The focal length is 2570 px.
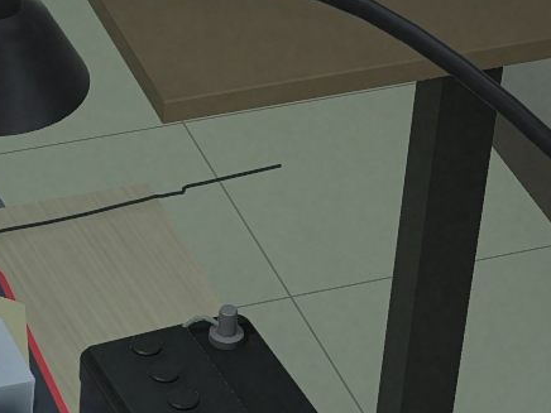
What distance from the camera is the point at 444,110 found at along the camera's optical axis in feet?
8.94

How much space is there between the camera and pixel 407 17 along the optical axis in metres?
2.64

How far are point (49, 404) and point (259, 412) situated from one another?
0.33 m

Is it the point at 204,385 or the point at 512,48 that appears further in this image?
the point at 512,48

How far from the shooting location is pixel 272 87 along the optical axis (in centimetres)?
252.4

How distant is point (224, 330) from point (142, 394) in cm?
8.7

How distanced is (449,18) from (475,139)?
17.9 cm

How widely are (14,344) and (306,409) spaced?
343 millimetres

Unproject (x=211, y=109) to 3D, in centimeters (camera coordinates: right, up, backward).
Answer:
(-6.2, 9.5, -251.1)

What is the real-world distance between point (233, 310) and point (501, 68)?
1.01 metres

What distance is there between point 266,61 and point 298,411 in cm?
87.0

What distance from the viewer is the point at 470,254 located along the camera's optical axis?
2.87m

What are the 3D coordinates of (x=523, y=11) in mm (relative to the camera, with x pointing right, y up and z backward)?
(256, 201, -2659)

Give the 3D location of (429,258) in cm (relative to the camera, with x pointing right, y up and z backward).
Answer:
(17.0, -5.7, -284.4)

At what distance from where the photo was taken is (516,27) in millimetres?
2634

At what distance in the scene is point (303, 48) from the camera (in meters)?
2.58

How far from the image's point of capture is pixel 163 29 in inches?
101.81

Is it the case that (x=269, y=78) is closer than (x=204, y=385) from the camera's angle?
No

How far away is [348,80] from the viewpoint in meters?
2.56

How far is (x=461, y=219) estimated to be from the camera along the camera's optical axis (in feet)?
9.28
